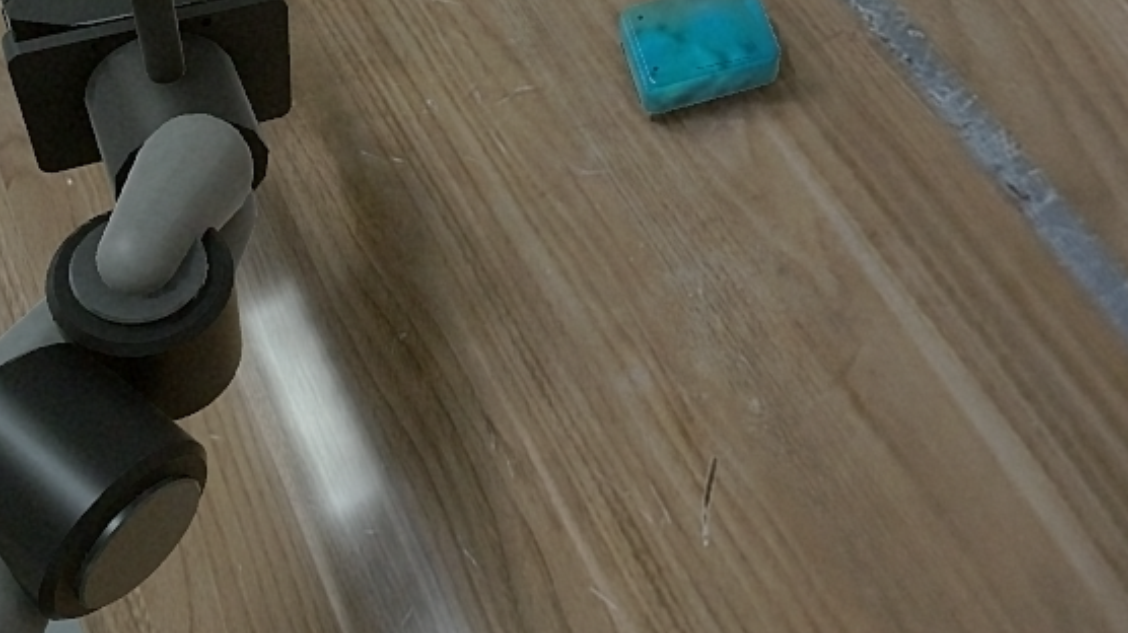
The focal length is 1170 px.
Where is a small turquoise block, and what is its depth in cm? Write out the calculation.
Location: (705, 23)
Edge pixels: (627, 63), (769, 24)
Apparent size = sqrt((769 - 627)^2 + (63 - 24)^2) = 147 px
Physical size ≈ 6.9 cm
Distance from the camera = focal length * physical size / apparent size = 1170 * 6.9 / 147 = 54.9 cm
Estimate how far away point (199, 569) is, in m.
0.53
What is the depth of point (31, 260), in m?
0.61
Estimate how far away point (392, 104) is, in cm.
60.8
